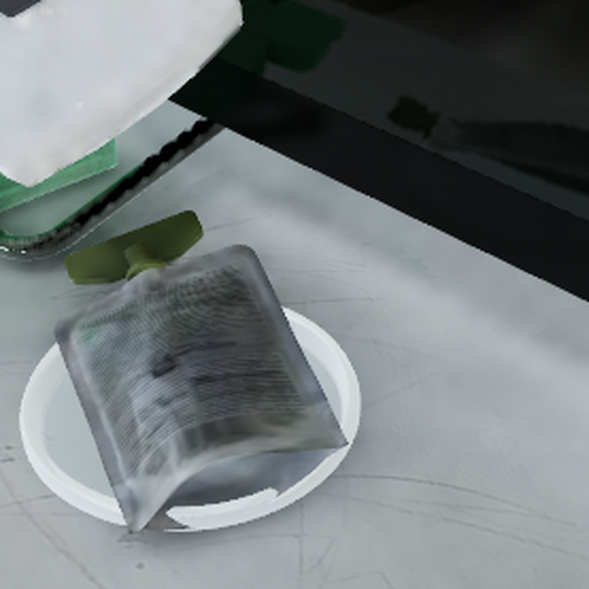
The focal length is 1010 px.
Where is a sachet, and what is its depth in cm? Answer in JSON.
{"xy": [211, 400], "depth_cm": 31.8}
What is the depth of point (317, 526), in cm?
33.1
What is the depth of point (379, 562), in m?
0.321
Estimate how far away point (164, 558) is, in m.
0.317
